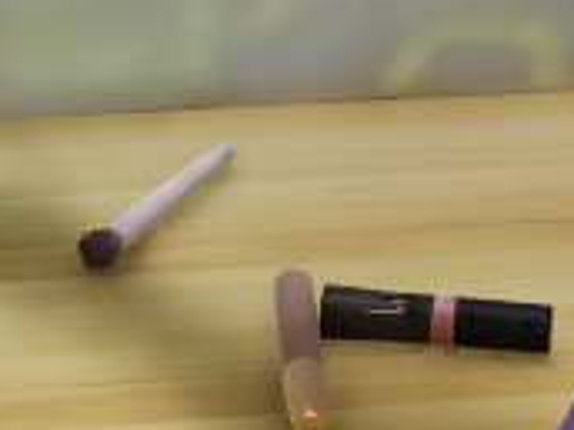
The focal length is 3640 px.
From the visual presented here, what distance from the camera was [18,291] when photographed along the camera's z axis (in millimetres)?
1283

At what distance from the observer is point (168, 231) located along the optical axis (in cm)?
134.8

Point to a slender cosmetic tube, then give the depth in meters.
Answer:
(298, 368), 1.184 meters

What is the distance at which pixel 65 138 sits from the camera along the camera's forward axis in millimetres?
1450

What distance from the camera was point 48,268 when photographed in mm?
1307

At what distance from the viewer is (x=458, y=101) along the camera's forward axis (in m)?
1.511

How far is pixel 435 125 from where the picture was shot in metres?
1.480

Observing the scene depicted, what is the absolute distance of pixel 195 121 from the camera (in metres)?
1.476

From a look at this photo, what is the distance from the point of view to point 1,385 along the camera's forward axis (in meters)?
1.199

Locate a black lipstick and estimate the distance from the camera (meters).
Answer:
(498, 335), 1.233 meters

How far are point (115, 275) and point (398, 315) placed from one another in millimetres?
120

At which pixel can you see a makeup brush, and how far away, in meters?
[165, 195], 1.356 meters

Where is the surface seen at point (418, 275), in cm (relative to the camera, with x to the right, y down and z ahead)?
(4.7, 2.2, 131.2)

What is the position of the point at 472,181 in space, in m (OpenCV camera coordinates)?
(0.071, -0.013, 1.413)
